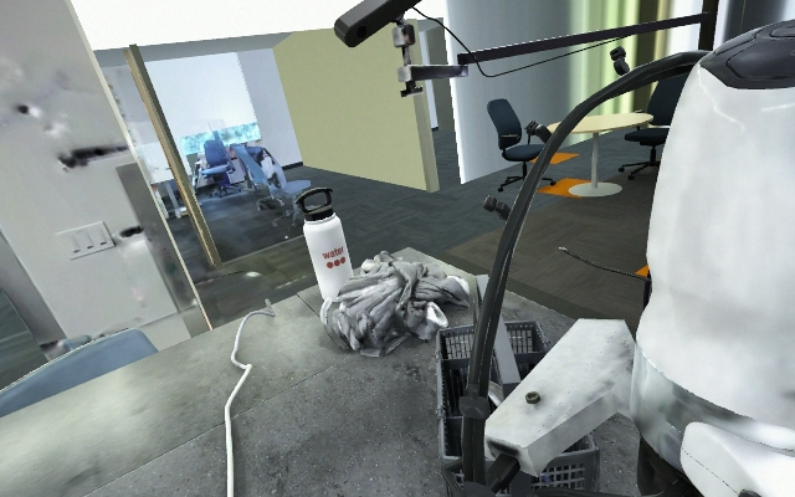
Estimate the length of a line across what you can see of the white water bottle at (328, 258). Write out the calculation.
True span ≈ 8.9 cm
Edges: (313, 262), (348, 253)
Apparent span = √((348 − 313)² + (262 − 253)²) = 36 px
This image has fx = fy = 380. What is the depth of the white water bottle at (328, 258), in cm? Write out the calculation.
Depth = focal length × true span ÷ apparent span = 380 × 8.9 ÷ 36 = 93.9 cm
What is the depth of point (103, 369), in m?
1.101
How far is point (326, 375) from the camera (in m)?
0.706
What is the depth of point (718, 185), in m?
0.125
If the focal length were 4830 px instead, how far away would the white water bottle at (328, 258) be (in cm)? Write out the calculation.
Depth = focal length × true span ÷ apparent span = 4830 × 8.9 ÷ 36 = 1194.1 cm
